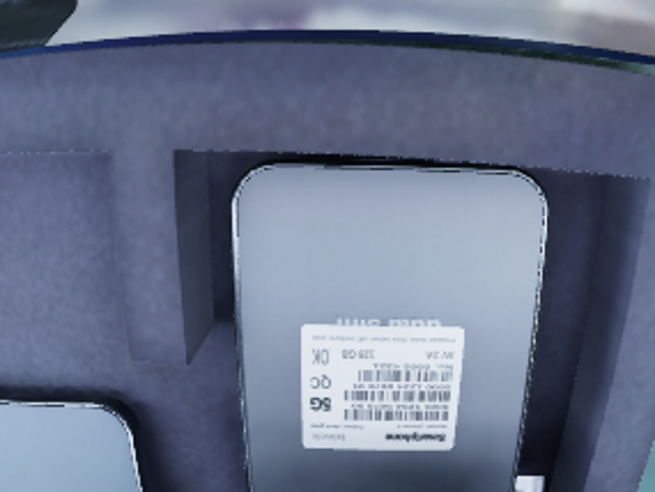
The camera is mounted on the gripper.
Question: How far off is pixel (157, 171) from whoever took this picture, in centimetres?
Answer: About 11.9 cm from the camera.

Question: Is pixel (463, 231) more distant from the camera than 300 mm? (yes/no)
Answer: No.

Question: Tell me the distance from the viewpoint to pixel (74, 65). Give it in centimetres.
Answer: 11.4 cm, roughly.

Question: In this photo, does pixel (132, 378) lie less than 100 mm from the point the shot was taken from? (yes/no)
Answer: No.

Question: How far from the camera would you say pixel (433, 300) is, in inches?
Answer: Maybe 5.4 in.

